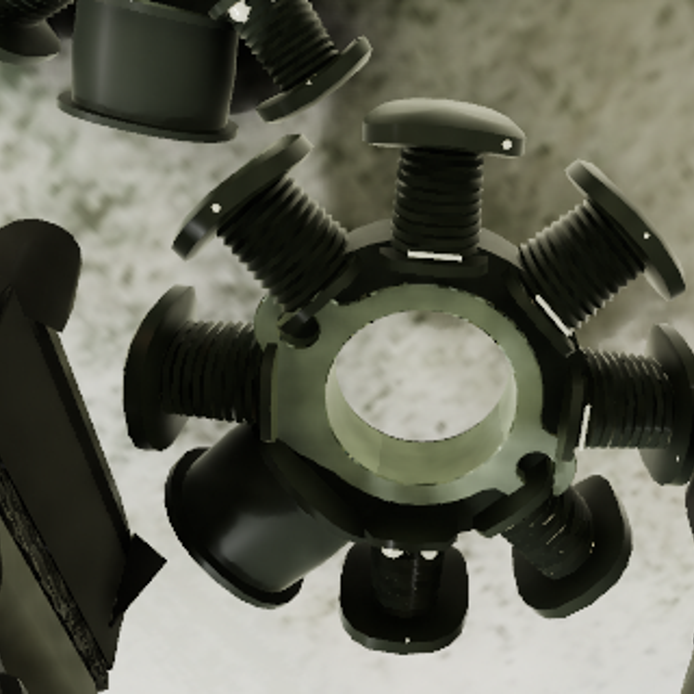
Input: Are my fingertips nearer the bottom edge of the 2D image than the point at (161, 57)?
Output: yes
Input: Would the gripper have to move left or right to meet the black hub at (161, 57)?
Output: left
